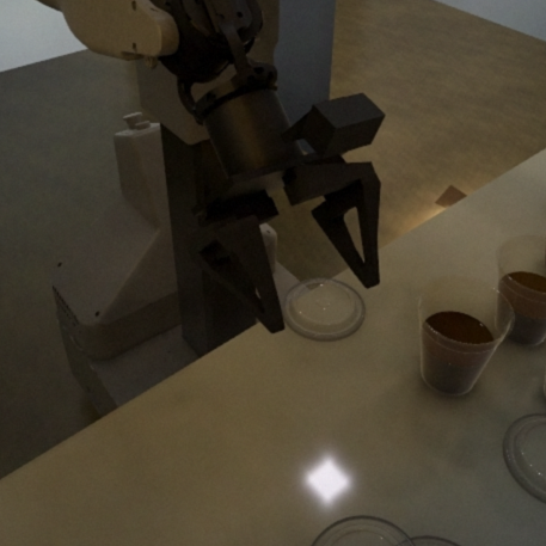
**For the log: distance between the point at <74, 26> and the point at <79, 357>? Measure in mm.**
Somewhere around 1028 millimetres.

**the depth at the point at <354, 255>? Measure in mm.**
Depth: 493 millimetres.

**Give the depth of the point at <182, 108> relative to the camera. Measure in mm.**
About 947 millimetres.

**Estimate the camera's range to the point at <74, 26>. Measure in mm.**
About 529 millimetres from the camera.

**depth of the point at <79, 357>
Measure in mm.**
1451 millimetres, roughly.

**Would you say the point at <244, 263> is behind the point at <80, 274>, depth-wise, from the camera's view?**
no

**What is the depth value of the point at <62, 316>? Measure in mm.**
It's roughly 1454 millimetres from the lens.

